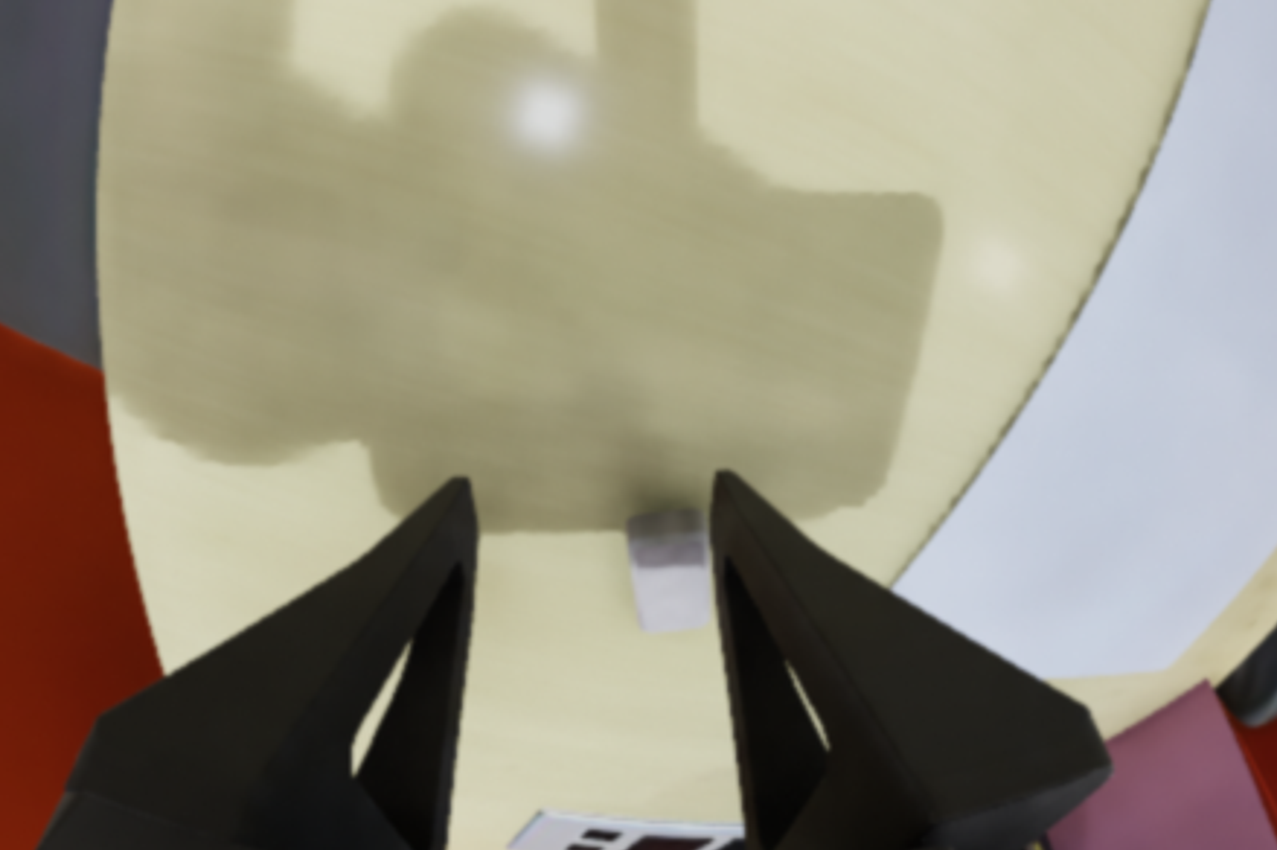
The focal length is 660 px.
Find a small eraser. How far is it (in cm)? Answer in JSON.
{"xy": [661, 595], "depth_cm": 13.6}
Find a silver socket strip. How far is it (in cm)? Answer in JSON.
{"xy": [559, 825], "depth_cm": 23.1}
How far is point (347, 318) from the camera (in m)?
0.117
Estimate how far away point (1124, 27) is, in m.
0.083
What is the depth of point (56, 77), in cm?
34.5
